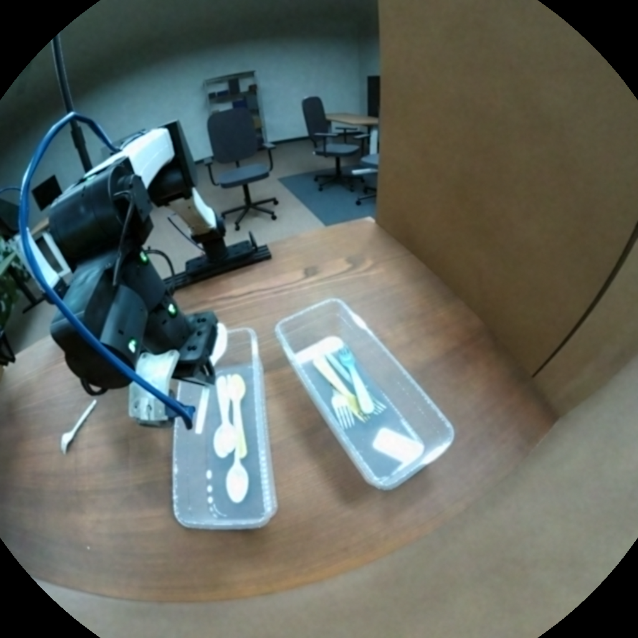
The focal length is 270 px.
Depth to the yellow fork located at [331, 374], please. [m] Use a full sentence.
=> From the lens, the yellow fork located at [331, 374] is about 0.475m away.
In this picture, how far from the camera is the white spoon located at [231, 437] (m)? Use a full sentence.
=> The estimated depth of the white spoon located at [231, 437] from the camera is 0.400m.
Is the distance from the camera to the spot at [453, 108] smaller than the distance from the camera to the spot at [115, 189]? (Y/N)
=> N
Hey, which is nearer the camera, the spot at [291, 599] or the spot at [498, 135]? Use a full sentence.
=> In this photo, of the spot at [291, 599] and the spot at [498, 135], the one closer to the camera is the spot at [291, 599].
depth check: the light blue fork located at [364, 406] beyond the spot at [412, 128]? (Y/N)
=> N
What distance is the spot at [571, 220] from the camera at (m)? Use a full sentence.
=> The spot at [571, 220] is at a depth of 0.264m.
